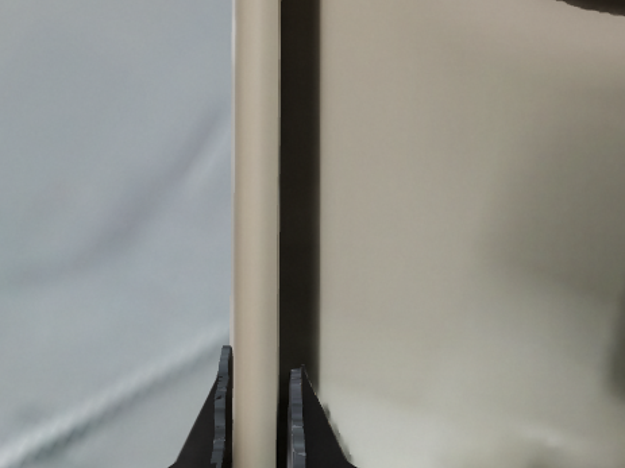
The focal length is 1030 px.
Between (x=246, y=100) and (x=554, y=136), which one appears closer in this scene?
(x=246, y=100)

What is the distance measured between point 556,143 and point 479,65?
2.1 cm

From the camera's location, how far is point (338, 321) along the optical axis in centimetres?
18.7

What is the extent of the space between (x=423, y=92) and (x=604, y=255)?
4.6 cm

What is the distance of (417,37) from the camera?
0.190m

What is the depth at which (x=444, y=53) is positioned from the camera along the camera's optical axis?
0.627 ft

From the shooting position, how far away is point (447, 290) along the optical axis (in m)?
0.191

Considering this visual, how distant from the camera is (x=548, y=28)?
7.67 inches

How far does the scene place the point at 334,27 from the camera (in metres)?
0.187

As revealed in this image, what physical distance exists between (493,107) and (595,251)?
0.034 meters

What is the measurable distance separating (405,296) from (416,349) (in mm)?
10

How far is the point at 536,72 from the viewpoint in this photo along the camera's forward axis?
0.194 meters

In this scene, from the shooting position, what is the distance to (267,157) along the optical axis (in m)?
0.127

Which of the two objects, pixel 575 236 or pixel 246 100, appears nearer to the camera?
pixel 246 100

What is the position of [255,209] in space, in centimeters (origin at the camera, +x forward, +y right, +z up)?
(12.7, -0.7, 0.3)

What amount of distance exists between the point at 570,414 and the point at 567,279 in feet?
0.083

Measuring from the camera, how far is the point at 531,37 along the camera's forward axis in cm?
19.4

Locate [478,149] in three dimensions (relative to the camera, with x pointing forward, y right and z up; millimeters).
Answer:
(192, 31, 16)

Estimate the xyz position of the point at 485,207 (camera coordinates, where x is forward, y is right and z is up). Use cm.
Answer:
(19.3, 3.2, 0.5)

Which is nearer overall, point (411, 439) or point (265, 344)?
point (265, 344)

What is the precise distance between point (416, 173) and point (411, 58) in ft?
0.069
